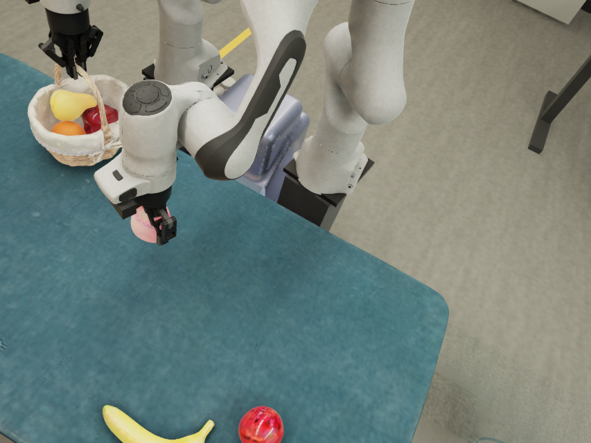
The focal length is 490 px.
far object the surface at column 268, row 115 vs the yellow fruit at column 66, row 105: The yellow fruit at column 66, row 105.
the surface at column 253, row 169 distance from viewpoint: 142.6 centimetres.
estimated depth of the surface at column 158, row 210: 88.1 centimetres.
the surface at column 285, row 181 distance from viewpoint: 130.1 centimetres.
